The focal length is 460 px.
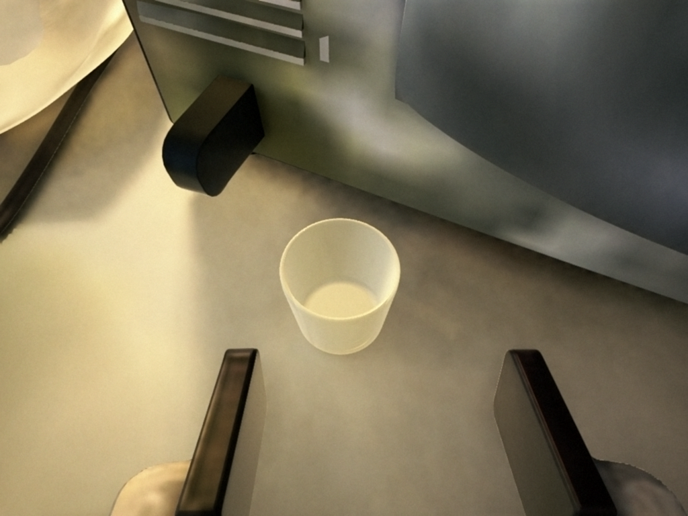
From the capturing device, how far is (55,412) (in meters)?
0.16

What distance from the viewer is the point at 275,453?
0.507 feet

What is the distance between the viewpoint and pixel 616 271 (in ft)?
0.53

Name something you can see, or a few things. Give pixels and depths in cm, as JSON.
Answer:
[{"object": "power cord", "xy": [48, 149], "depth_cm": 22.2}, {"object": "small translucent cup", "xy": [351, 310], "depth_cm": 17.9}]

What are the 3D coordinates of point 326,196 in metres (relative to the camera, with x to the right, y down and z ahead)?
(-0.008, -0.029, 0.214)

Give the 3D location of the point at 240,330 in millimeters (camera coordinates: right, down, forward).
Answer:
(-40, 28, 178)

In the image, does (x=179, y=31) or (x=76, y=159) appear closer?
(x=179, y=31)

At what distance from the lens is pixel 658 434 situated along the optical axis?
0.16 m

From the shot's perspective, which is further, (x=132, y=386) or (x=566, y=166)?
(x=132, y=386)

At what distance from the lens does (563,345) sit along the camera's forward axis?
175mm

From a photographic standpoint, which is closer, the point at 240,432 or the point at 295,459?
the point at 240,432

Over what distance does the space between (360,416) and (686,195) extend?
0.381 feet

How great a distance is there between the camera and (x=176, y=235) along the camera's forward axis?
0.20 metres

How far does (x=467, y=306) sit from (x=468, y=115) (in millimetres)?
90

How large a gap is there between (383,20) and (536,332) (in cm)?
12.6

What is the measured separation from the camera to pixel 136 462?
153 millimetres

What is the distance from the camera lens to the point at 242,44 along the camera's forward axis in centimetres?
15.0

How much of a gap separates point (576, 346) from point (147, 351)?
164 millimetres
